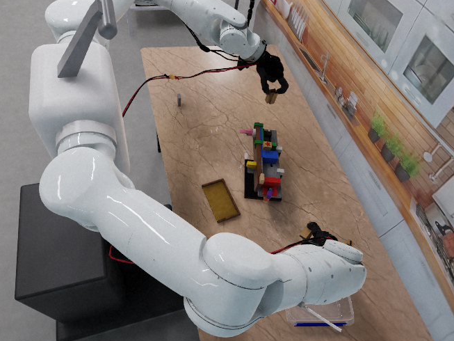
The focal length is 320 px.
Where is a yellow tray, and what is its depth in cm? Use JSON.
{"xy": [218, 195], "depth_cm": 114.2}
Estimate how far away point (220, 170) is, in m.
1.205
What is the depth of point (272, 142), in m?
1.128
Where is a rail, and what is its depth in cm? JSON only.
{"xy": [256, 173], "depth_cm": 101.6}
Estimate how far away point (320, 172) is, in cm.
126.9
